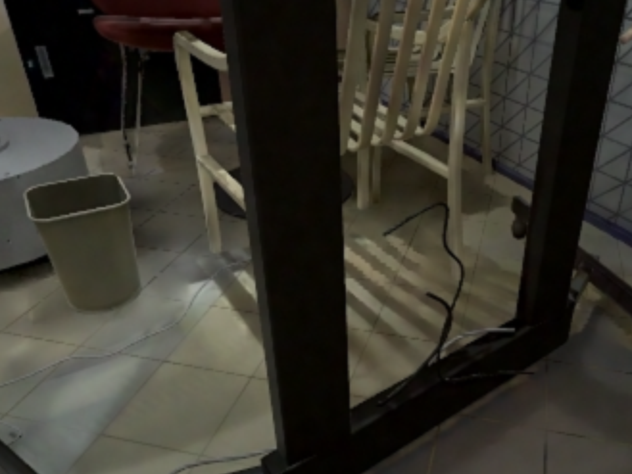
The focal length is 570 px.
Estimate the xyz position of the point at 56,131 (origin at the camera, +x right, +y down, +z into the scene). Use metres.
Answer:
(-0.685, -0.289, 1.733)

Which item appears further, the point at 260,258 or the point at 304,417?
the point at 304,417

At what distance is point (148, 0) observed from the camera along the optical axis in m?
2.26

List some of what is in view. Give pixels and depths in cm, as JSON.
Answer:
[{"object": "beige bin", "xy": [77, 225], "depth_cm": 133.7}, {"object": "cream slatted chair", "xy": [456, 33], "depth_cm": 116.0}]

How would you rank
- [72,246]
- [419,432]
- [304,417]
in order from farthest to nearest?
[72,246], [419,432], [304,417]

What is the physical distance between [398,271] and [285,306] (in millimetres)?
863

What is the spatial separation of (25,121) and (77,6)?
749 mm

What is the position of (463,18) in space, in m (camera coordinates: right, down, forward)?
(0.308, -0.449, 1.140)

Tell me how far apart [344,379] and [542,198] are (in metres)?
0.45

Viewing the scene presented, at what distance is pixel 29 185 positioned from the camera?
1.51 m

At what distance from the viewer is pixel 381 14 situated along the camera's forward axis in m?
1.04

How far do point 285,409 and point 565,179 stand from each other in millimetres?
577

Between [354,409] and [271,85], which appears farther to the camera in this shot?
[354,409]

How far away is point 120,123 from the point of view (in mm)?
2577

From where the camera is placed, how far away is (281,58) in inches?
22.54

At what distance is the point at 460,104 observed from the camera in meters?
1.28

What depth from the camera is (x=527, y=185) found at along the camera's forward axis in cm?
191.2

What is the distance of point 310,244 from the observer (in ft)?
2.25
